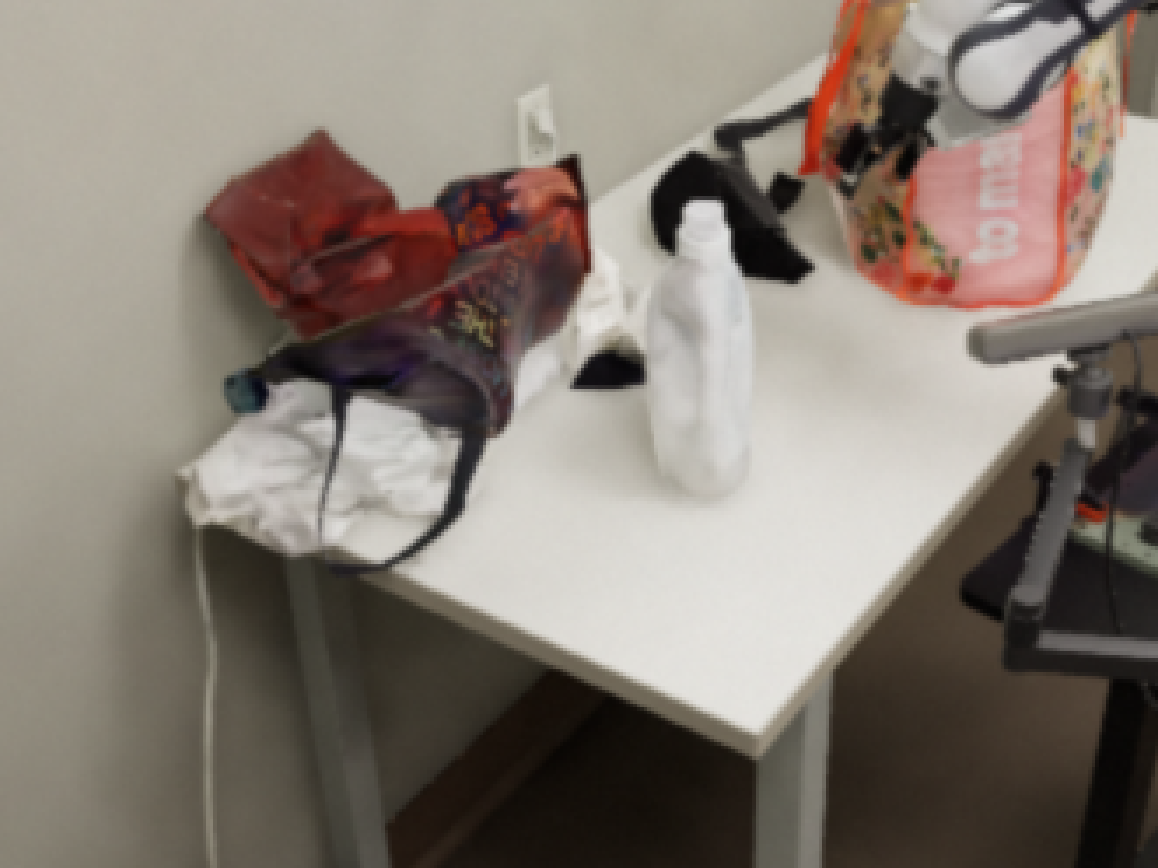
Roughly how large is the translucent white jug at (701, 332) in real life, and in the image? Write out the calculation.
Real size ≈ 27.7 cm
Endpoints: (701, 241), (701, 497)
Size in pixels = 497 - 241 = 256 px
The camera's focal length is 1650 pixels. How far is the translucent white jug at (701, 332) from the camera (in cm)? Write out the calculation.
Depth = focal length * real size / size in pixels = 1650 * 27.7 / 256 = 178.5 cm
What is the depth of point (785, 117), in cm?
263.1
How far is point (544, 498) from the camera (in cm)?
179.7
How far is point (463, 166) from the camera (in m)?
2.133
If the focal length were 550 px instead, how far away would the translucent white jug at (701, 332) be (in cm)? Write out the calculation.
Depth = focal length * real size / size in pixels = 550 * 27.7 / 256 = 59.5 cm
